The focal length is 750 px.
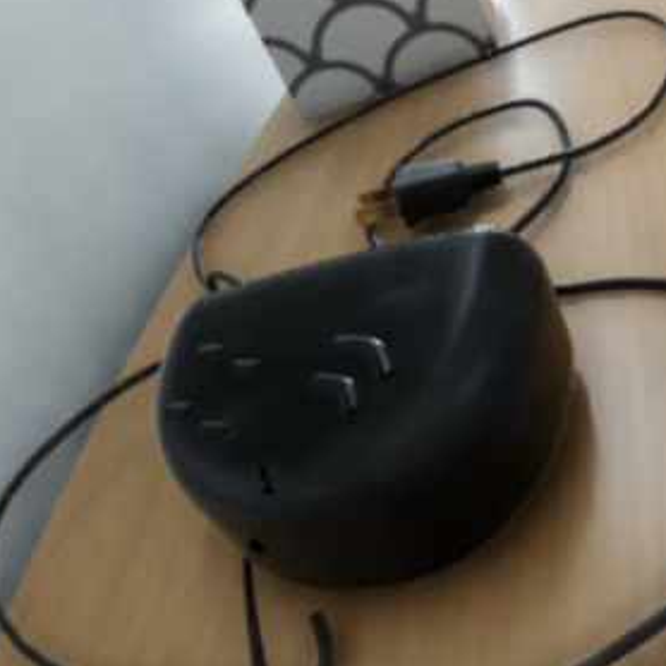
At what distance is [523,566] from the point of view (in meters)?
0.145

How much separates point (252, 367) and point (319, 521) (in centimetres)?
3.8

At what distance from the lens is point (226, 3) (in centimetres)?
48.2

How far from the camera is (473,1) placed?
1.064 ft

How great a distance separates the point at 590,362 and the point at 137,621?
0.135 meters

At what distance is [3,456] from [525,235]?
0.217m

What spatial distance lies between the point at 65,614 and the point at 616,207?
0.205 metres

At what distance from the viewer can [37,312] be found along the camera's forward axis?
312 mm

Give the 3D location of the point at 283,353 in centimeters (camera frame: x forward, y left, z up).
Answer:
(16.2, 1.1, -0.4)

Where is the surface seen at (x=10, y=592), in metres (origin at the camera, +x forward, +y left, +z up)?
(0.269, 0.131, -0.102)

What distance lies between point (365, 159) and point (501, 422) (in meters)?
0.201

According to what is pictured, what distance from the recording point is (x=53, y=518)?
0.233 metres

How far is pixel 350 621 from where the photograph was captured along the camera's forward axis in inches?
6.11

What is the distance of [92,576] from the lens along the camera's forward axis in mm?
204

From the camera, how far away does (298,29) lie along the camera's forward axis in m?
0.348

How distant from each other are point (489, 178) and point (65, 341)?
0.654 ft

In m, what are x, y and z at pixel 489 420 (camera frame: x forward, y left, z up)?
(0.138, -0.029, -0.017)

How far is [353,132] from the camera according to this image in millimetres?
345
